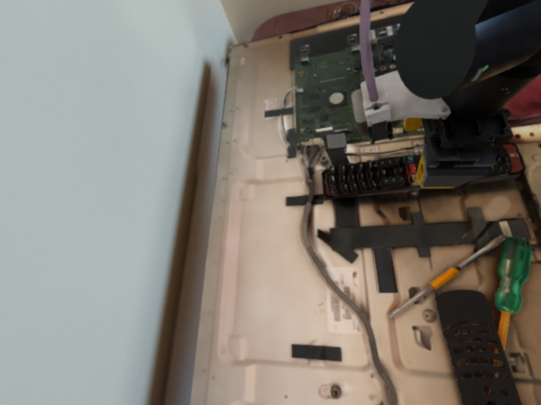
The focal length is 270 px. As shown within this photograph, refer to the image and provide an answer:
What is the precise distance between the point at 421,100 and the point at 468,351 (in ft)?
0.886

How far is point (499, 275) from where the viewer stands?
305mm

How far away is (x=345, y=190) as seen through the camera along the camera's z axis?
0.375m

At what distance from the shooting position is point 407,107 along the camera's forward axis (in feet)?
0.790

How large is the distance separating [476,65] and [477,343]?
29.1 centimetres

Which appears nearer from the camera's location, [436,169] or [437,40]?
[437,40]

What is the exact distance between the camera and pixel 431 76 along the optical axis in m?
0.165

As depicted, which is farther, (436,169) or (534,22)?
(436,169)

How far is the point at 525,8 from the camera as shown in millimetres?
137

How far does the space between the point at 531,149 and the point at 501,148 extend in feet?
0.129

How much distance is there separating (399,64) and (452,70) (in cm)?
4.0

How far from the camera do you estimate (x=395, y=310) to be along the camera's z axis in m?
0.322

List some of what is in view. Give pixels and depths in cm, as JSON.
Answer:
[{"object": "yellow-sleeved screwdriver shaft", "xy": [433, 285], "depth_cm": 31.9}, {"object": "green-handled screwdriver", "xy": [511, 260], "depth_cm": 29.5}]

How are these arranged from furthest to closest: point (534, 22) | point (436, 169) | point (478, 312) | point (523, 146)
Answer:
1. point (523, 146)
2. point (478, 312)
3. point (436, 169)
4. point (534, 22)

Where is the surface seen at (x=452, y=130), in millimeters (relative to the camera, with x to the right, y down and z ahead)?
(162, -63, 233)

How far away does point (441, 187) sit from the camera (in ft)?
0.956

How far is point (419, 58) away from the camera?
0.167m

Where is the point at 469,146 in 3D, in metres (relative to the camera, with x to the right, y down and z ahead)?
(0.179, -0.049, 0.236)
